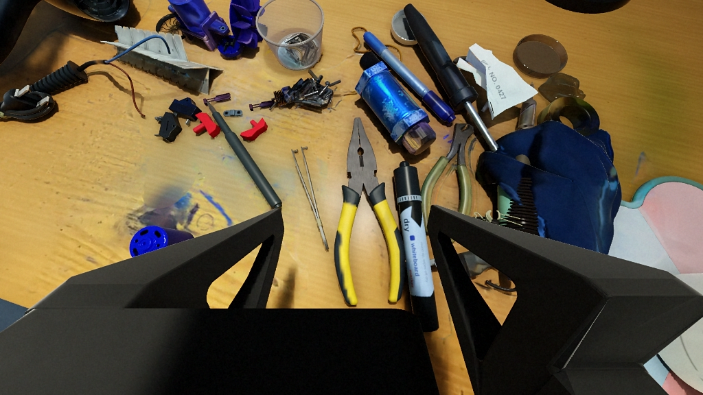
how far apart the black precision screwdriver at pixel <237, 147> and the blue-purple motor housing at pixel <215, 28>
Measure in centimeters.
13.3 centimeters
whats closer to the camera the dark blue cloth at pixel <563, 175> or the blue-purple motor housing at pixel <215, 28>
The dark blue cloth
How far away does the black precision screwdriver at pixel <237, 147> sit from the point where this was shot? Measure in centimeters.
21.4 centimeters
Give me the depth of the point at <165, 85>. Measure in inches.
9.7 inches
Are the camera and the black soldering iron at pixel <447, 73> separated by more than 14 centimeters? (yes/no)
Yes
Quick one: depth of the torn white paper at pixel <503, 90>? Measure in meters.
0.212 meters
